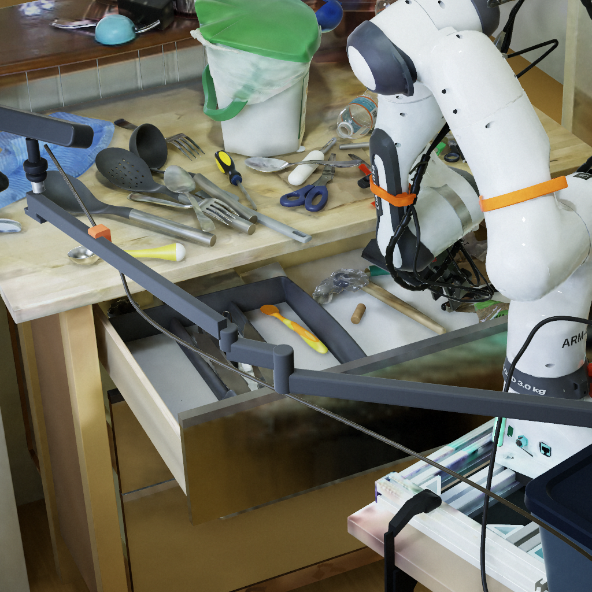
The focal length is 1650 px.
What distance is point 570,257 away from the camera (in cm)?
215.4

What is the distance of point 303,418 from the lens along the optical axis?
7.984 ft

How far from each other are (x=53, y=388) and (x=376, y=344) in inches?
23.76

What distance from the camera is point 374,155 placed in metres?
2.433

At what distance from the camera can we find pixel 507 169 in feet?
7.061

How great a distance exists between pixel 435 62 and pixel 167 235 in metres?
0.710

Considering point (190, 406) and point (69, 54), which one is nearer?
point (190, 406)

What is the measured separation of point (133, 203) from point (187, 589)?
730mm

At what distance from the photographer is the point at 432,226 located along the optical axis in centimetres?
250.4

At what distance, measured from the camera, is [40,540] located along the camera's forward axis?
11.330 ft

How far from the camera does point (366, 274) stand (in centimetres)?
293.5

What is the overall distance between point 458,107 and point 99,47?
1059 mm

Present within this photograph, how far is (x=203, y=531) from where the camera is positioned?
9.729 ft

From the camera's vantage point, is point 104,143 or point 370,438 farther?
point 104,143

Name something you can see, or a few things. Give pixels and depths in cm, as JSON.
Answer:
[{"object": "bucket", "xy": [257, 76], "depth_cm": 279.8}, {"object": "metal utensil", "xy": [182, 182], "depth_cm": 277.7}, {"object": "large spoon", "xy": [201, 238], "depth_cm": 266.4}, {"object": "slotted spoon", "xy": [108, 163], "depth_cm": 286.5}]

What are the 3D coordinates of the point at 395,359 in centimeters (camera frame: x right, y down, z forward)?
(14.7, 9.4, 245.2)

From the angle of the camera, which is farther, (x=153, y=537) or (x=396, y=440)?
(x=153, y=537)

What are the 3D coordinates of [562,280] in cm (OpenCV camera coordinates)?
(34.8, -2.0, 216.1)
